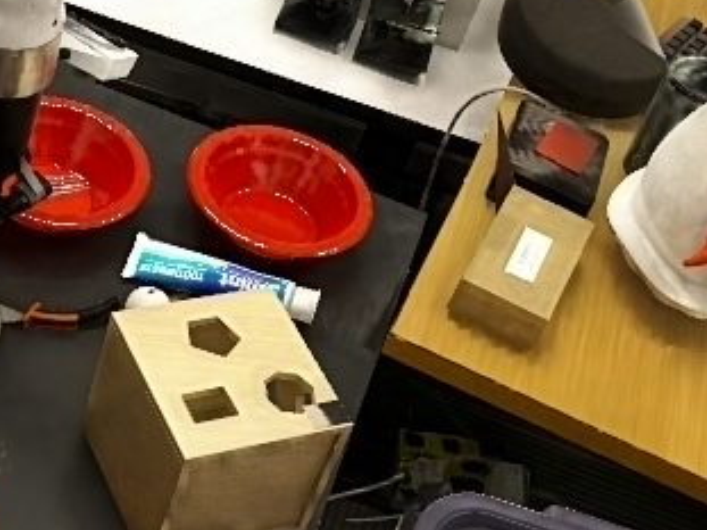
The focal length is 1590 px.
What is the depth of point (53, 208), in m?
1.470
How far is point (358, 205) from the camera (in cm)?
148.4
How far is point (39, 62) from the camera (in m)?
1.152
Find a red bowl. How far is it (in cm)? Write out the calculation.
Pixel: (242, 183)
Edge pixels: (193, 150), (363, 235)
Size in pixels = √((363 - 193)² + (235 - 150)²) = 190 px
True size ≈ 17.8 cm
Depth = focal length · true size / size in pixels = 1590 · 17.8 / 190 = 149.0 cm
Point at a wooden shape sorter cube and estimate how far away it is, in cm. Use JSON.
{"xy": [205, 446], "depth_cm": 112.6}
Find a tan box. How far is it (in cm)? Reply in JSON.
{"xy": [526, 265], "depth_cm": 143.9}
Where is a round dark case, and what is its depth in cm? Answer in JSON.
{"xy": [571, 5], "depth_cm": 172.9}
